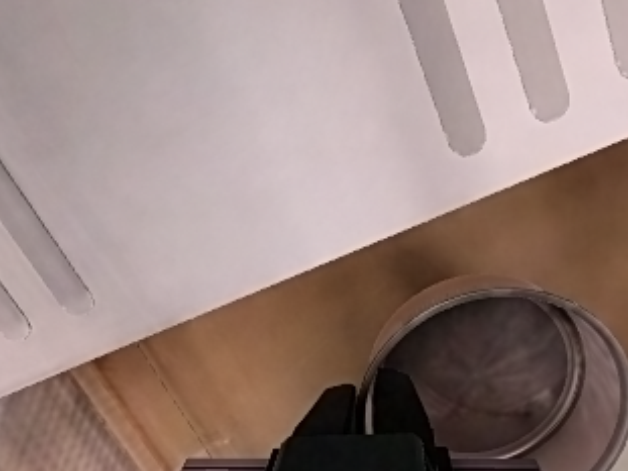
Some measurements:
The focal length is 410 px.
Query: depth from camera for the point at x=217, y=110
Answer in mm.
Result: About 94 millimetres
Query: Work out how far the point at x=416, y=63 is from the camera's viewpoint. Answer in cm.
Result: About 8.4 centimetres
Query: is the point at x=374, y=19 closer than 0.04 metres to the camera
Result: Nope
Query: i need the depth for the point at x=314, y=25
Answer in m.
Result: About 0.086 metres
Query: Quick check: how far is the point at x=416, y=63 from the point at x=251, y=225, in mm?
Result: About 52 millimetres
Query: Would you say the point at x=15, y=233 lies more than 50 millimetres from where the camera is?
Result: Yep
